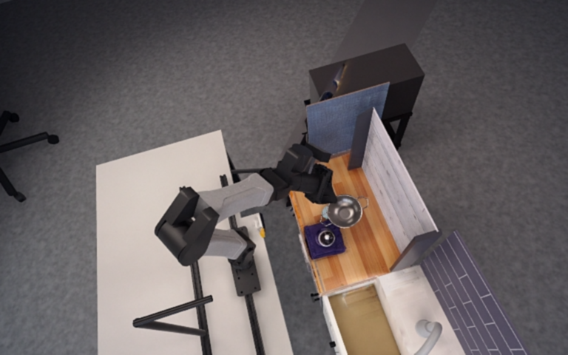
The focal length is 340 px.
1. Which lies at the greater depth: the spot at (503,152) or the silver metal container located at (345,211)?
The spot at (503,152).
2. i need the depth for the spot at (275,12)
2.30 metres.
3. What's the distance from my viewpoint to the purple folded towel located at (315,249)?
1.00 metres.
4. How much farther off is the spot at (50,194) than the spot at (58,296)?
0.26 metres.
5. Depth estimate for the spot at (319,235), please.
1.00 metres.
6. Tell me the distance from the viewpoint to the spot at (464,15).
2.10 metres.
